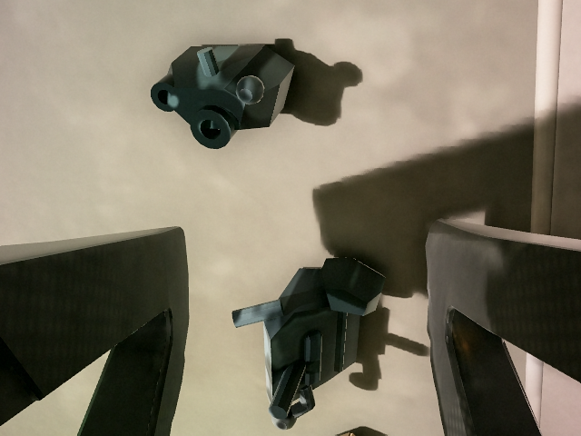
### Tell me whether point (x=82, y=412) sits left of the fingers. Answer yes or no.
yes

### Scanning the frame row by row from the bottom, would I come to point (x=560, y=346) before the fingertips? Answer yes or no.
yes

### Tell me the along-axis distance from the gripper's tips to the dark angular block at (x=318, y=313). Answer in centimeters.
about 0.8 cm

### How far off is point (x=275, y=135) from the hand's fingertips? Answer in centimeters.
about 2.1 cm

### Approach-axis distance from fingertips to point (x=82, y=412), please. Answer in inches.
about 1.9 in

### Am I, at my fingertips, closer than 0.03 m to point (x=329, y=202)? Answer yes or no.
yes

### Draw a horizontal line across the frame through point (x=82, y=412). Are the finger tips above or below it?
above

